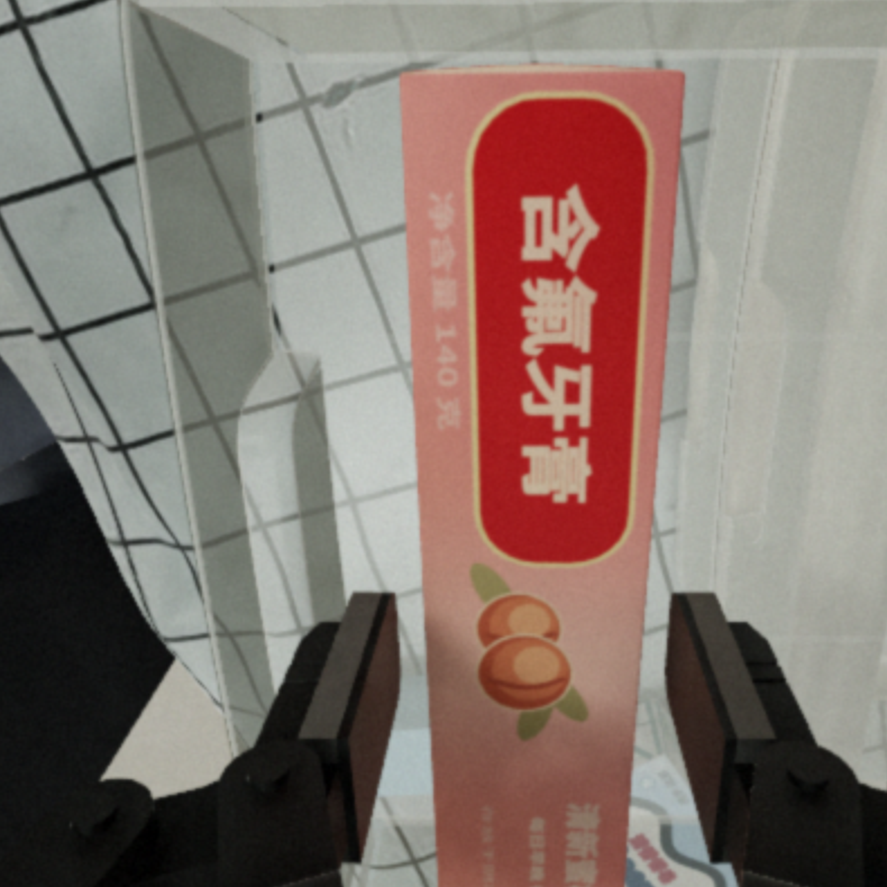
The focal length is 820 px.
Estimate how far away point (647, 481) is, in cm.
13.1
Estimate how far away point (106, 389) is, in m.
0.311
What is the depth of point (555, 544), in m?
0.136
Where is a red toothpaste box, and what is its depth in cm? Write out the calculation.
Pixel: (492, 340)
Opposite edges: (419, 518), (652, 518)
Size in the image = 652 − 419 = 233 px
True size ≈ 3.8 cm
Depth = focal length × true size / size in the image = 820 × 3.8 / 233 = 13.4 cm
